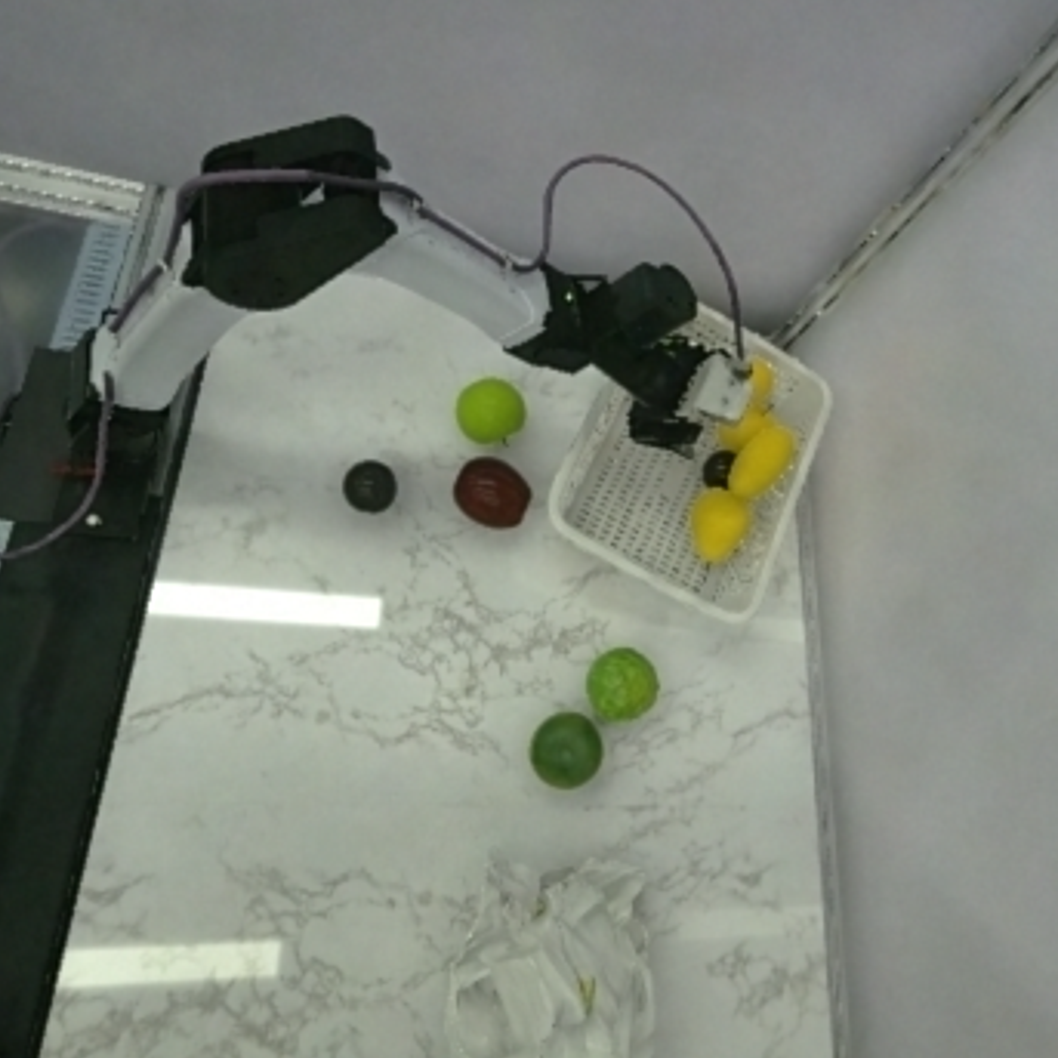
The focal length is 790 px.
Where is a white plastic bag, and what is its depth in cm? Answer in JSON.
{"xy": [541, 951], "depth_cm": 64.1}
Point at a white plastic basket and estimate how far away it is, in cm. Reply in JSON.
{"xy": [575, 467], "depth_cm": 83.1}
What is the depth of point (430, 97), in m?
0.78
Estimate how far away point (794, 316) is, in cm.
110.5
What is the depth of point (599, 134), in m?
0.82
